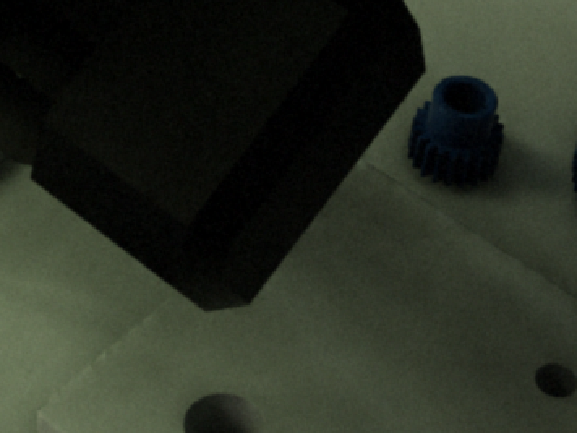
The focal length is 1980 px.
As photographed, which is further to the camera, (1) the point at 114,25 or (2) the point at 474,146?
(2) the point at 474,146

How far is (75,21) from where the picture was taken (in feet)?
1.111

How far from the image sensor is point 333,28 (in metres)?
0.318

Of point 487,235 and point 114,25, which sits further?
point 487,235

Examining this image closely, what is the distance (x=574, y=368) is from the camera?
42.9 cm

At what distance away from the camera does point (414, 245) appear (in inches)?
17.67

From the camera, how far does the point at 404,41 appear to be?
0.327 meters

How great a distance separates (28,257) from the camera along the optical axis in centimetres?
45.4

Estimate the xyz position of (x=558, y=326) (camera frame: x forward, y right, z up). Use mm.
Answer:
(437, 59, -24)

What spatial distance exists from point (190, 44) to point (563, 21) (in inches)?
8.77

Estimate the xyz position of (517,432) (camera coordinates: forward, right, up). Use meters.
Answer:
(0.416, 0.048, -0.045)

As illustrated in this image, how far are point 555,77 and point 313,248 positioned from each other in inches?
4.01

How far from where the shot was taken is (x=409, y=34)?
331 millimetres

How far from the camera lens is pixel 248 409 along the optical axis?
0.417 meters

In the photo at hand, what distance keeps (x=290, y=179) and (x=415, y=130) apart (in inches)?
6.32
